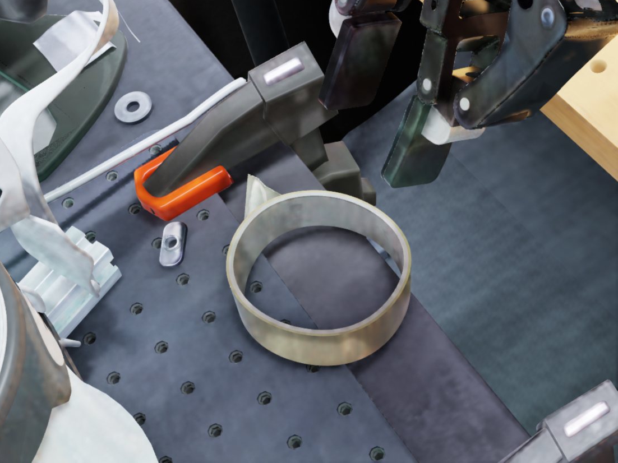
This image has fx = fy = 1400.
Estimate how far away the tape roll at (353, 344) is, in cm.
61.4
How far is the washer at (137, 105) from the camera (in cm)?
71.8
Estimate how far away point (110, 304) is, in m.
0.653
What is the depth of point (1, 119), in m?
0.589
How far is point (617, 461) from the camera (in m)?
1.447
